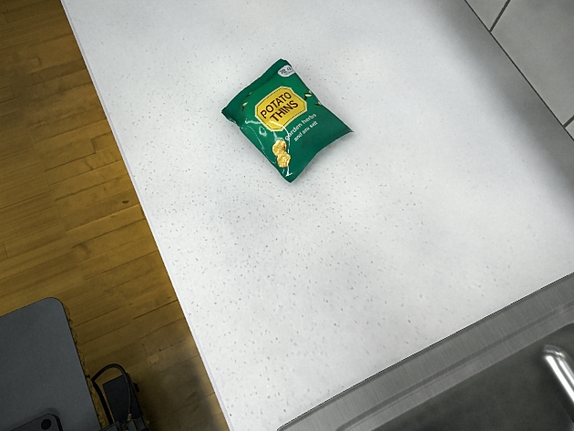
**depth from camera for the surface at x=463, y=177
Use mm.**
roughly 705 mm

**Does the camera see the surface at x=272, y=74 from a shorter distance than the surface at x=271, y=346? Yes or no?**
no

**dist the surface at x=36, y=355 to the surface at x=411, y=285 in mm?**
roughly 507 mm

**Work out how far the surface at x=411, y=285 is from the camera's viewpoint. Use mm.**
roughly 638 mm

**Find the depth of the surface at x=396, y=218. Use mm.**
roughly 674 mm

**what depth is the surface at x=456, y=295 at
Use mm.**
roughly 637 mm

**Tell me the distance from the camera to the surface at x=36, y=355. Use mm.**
roughly 651 mm

